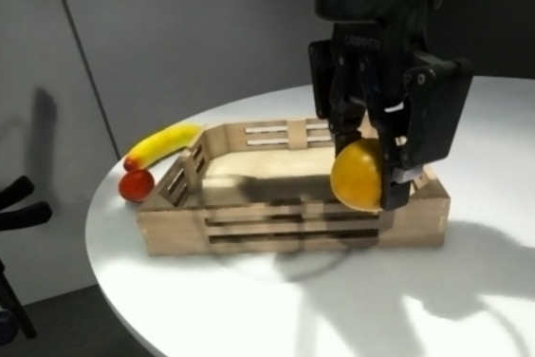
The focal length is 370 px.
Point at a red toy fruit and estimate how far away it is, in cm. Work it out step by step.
Location: (134, 184)
Edges: (123, 198), (149, 171)
Size in pixels = √((149 − 123)² + (198 − 171)²) = 37 px
Physical size ≈ 4.9 cm
Depth = focal length × physical size / size in pixels = 370 × 4.9 / 37 = 49.0 cm
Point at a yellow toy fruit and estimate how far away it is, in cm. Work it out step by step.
Location: (354, 159)
Edges: (355, 208), (359, 139)
Size in pixels = √((359 − 355)² + (208 − 139)²) = 69 px
Physical size ≈ 5.2 cm
Depth = focal length × physical size / size in pixels = 370 × 5.2 / 69 = 27.9 cm
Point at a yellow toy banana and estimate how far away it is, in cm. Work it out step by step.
Location: (164, 139)
Edges: (155, 134), (166, 154)
Size in pixels = √((166 − 155)² + (154 − 134)²) = 23 px
Physical size ≈ 3.7 cm
Depth = focal length × physical size / size in pixels = 370 × 3.7 / 23 = 59.5 cm
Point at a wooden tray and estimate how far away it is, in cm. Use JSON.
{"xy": [282, 186], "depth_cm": 49.4}
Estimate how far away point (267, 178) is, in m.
0.518
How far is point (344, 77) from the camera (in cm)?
25.4
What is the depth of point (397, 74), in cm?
21.5
